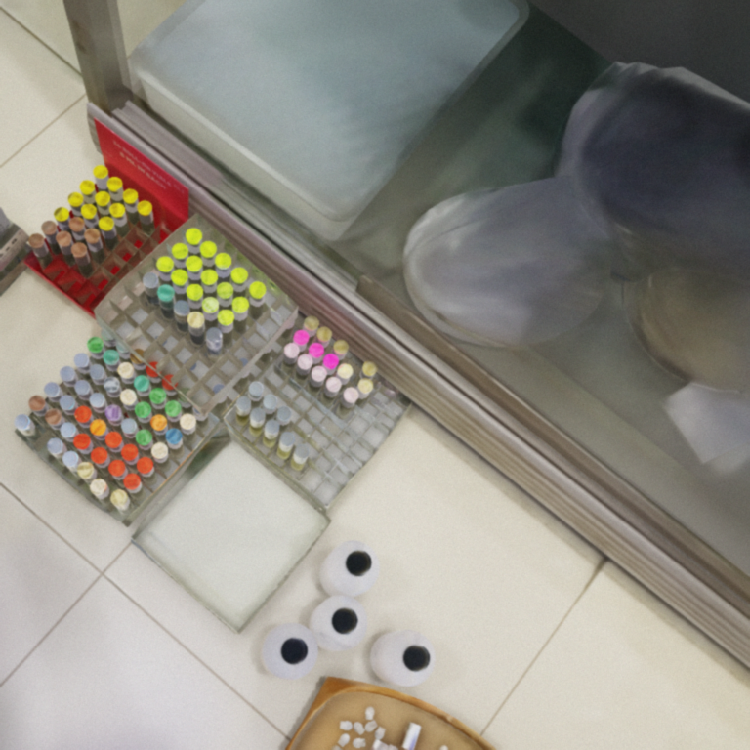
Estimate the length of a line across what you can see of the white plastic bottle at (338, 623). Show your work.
Actual size ~ 5.1 cm
Edges: (326, 599), (352, 648)
Apparent size = sqrt((352 - 326)**2 + (648 - 599)**2) = 55 px
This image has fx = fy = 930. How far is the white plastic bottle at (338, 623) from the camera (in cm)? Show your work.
Distance = focal length * actual size / apparent size = 930 * 5.1 / 55 = 86.2 cm
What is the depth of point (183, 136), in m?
0.951
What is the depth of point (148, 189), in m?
0.985
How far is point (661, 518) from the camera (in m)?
0.873
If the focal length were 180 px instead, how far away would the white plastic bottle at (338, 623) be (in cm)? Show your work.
Distance = focal length * actual size / apparent size = 180 * 5.1 / 55 = 16.7 cm
